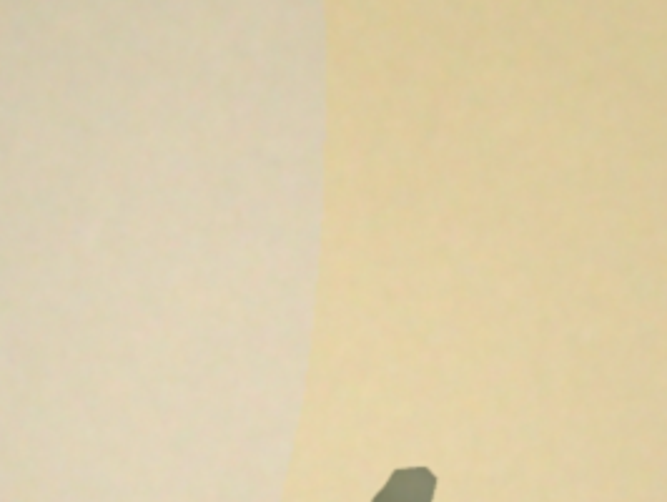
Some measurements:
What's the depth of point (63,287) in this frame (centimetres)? ~10.1 cm.
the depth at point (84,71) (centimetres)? ~9.0 cm.
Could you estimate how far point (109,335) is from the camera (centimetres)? ~10.6 cm.
